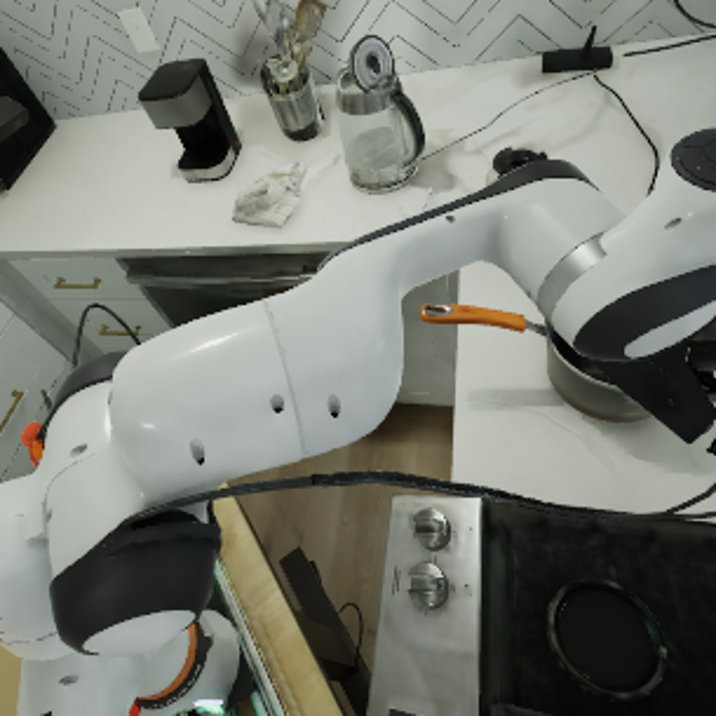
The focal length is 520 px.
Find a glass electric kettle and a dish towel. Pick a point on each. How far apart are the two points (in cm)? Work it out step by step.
Glass electric kettle: pixel (372, 73), depth ≈ 99.1 cm
Dish towel: pixel (242, 205), depth ≈ 122.1 cm
Offset in the image plane ≈ 34.3 cm
Depth offset = 122.1 − 99.1 = 23.0 cm
Distance = √(offset in the image plane² + depth offset²) = √(34.3² + 23.0²) = 41.3 cm
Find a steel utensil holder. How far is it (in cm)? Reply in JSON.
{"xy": [301, 104], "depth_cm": 130.1}
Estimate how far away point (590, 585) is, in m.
0.66
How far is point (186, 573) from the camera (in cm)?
31.8
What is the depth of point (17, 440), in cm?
165.7
